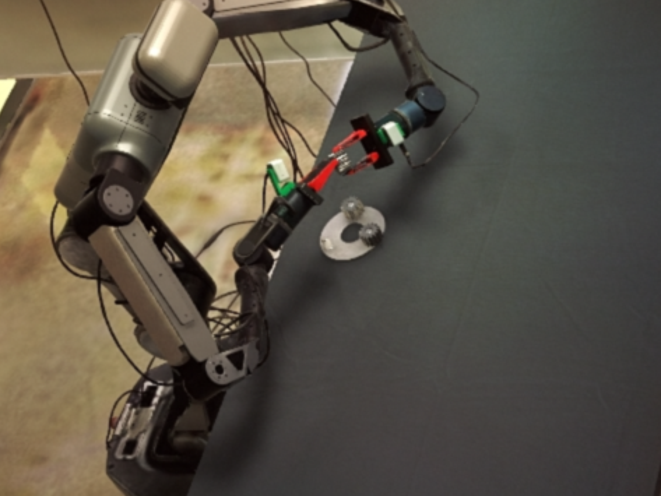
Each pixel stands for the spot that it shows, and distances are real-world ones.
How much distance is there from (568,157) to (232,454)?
870 mm

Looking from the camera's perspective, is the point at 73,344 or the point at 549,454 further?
the point at 73,344

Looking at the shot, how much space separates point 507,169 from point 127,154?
77.9 cm

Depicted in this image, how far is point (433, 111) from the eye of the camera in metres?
4.169

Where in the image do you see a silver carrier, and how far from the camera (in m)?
[357,252], 4.195 m

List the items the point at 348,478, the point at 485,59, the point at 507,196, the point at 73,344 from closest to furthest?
the point at 348,478
the point at 507,196
the point at 485,59
the point at 73,344

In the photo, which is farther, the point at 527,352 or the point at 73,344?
the point at 73,344

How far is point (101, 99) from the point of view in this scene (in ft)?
12.839

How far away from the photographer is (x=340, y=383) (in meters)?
4.000

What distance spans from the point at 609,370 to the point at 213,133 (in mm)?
2452

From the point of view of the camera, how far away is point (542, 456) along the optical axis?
3.714m

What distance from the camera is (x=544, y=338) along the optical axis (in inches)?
152.92

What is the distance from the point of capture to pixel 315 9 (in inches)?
166.07

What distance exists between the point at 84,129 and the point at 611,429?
1095mm

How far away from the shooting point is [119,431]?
4.939 m

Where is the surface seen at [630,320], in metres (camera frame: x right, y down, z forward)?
(0.537, 0.130, 3.836)

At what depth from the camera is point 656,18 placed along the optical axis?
4318 millimetres

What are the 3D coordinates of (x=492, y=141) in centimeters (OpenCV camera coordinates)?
(32.2, -21.1, 426.5)
